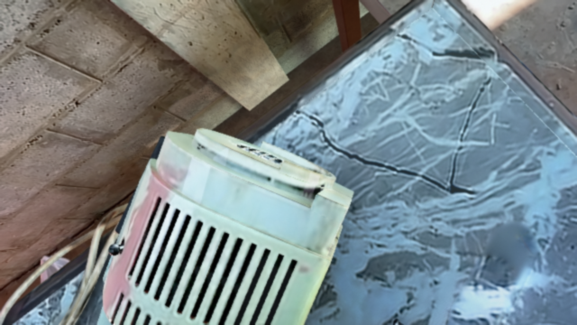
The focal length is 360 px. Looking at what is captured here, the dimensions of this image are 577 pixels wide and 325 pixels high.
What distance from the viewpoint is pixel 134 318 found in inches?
5.59

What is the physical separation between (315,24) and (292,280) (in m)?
1.160

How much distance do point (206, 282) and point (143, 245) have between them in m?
0.030

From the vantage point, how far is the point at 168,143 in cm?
15.5

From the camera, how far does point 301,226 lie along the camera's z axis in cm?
13.4

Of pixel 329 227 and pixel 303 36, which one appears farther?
pixel 303 36

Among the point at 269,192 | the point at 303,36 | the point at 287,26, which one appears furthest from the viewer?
the point at 303,36

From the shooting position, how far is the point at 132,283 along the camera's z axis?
0.143 meters

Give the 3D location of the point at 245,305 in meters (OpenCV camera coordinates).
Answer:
(-0.016, 0.055, 0.136)

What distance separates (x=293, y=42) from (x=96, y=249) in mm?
1051

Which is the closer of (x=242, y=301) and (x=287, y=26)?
(x=242, y=301)

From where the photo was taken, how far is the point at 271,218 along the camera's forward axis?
0.436 feet

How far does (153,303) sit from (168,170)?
52mm

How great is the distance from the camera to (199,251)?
5.24 inches

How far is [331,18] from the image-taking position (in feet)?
3.933

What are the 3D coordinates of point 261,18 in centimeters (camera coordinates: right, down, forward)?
(-7.4, -40.1, 99.0)

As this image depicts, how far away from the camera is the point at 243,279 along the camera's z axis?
0.133 metres

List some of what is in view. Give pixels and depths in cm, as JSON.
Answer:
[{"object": "beige power cord", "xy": [84, 286], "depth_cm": 25.5}]
